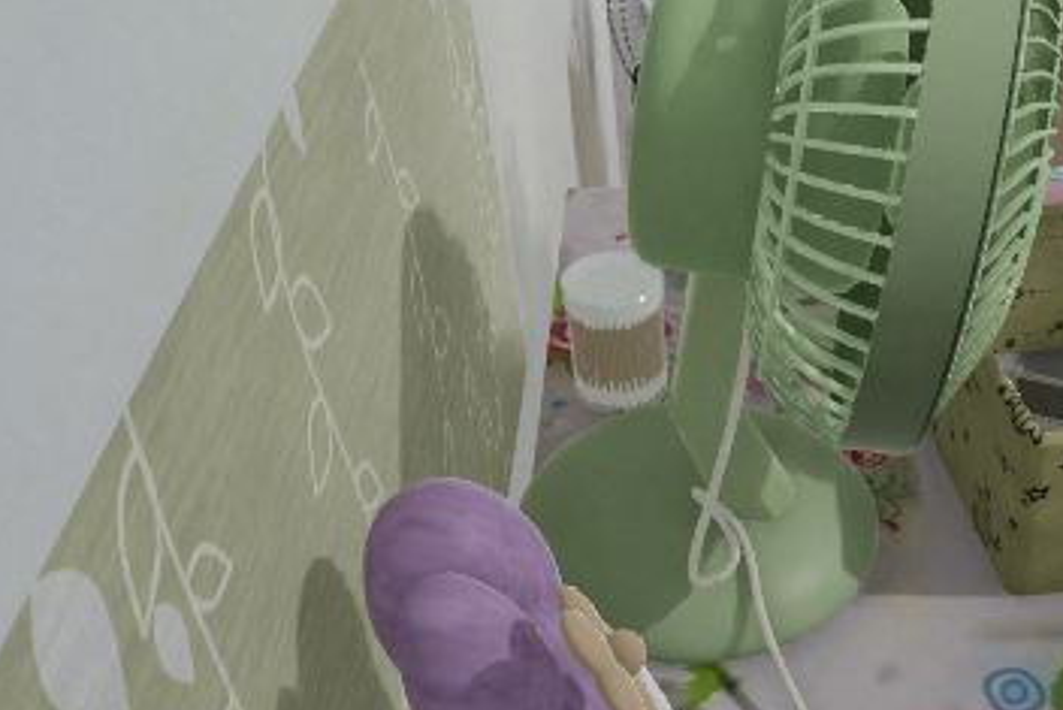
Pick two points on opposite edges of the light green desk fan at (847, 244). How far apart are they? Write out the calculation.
Real size ≈ 13.8 cm
Endpoints: (628, 186), (1017, 289)
Size in pixels = √((1017 - 628)² + (289 - 186)²) = 402 px
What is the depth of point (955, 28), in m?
0.363
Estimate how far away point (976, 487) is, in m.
0.630
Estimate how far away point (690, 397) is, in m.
0.556
